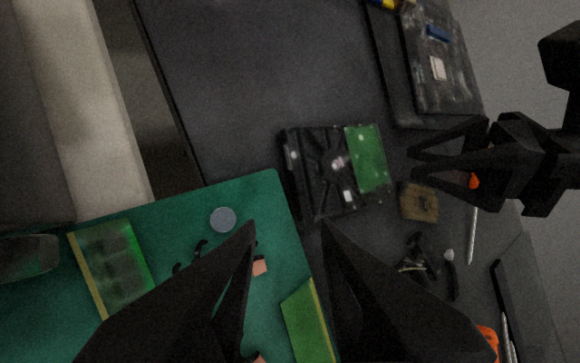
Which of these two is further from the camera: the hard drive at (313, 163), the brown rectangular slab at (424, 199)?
The brown rectangular slab
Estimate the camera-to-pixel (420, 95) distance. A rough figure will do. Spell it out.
Thirty-three centimetres
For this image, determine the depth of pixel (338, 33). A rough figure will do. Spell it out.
Twenty-seven centimetres
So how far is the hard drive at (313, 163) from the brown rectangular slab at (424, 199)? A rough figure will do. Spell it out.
Twenty-three centimetres
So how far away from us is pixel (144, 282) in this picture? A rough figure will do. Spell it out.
Twelve centimetres
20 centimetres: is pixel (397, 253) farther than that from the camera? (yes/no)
Yes
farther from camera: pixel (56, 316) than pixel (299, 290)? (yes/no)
No
